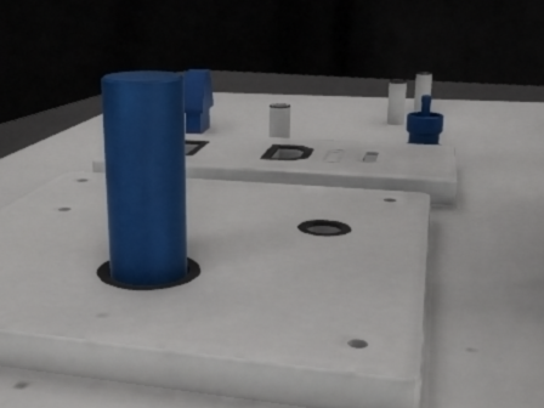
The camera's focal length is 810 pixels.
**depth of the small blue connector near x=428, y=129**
307 mm

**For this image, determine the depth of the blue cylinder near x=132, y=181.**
154 mm

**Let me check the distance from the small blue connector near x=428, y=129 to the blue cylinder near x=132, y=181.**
177 mm

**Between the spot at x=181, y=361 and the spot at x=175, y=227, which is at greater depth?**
the spot at x=175, y=227

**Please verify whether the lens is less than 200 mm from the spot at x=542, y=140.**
no

